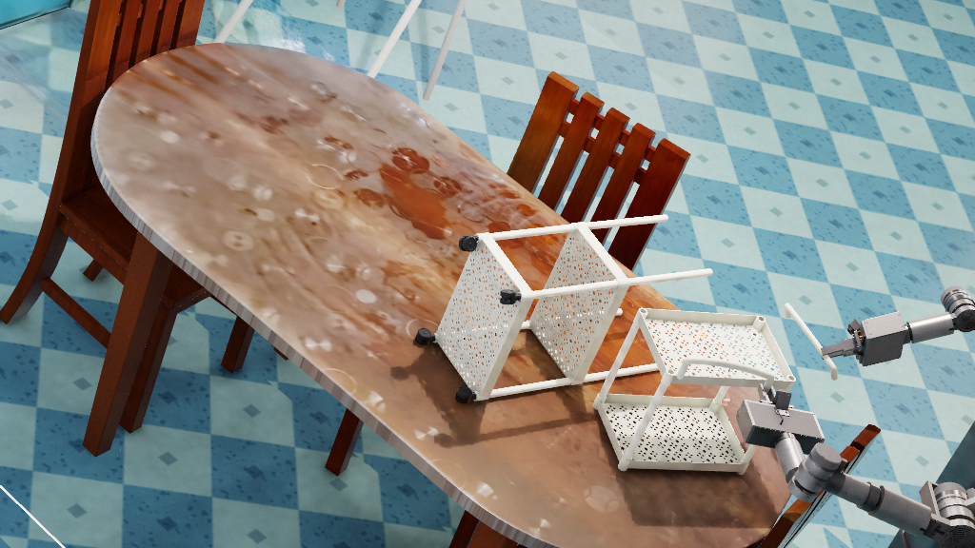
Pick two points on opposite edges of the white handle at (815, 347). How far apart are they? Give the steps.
Physical size ≈ 19.3 cm
Edge pixels: (784, 305), (837, 377)
Size in pixels = √((837 - 784)² + (377 - 305)²) = 89 px
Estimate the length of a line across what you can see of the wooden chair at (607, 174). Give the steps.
Physical size ≈ 39.3 cm
Edge pixels: (527, 126), (665, 209)
Size in pixels = √((665 - 527)² + (209 - 126)²) = 161 px
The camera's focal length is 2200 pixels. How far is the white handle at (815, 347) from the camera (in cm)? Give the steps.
Depth = focal length · physical size / size in pixels = 2200 · 19.3 / 89 = 477.1 cm
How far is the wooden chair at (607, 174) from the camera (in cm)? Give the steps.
Depth = focal length · physical size / size in pixels = 2200 · 39.3 / 161 = 537.0 cm
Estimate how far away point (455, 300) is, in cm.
461.2
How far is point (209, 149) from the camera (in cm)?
495.4
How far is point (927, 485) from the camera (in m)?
4.197
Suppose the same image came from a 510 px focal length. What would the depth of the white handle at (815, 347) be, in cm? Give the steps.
Depth = focal length · physical size / size in pixels = 510 · 19.3 / 89 = 110.6 cm
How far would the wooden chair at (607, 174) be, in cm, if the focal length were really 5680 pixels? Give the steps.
Depth = focal length · physical size / size in pixels = 5680 · 39.3 / 161 = 1386.5 cm
